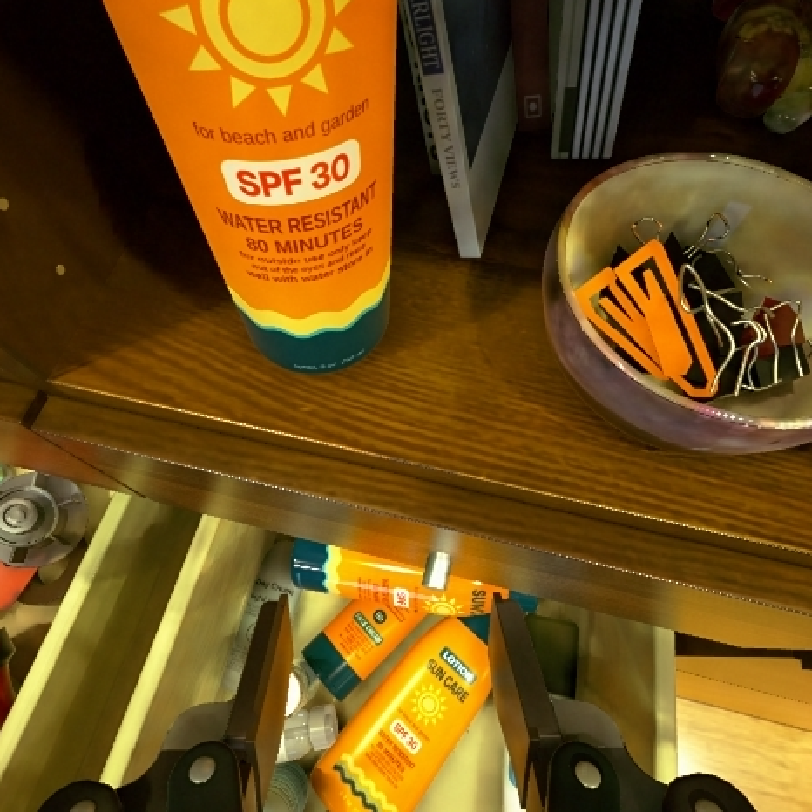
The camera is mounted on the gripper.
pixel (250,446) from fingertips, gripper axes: Left by 0.055 m, up by 0.014 m, forward by 0.071 m.
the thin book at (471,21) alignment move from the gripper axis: Right by 0.027 m, up by 0.160 m.
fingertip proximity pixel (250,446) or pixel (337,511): Pixel (337,511).
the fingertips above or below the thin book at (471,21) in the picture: Below.
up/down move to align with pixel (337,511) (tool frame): Down by 0.012 m.
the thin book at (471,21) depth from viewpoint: 0.167 m.
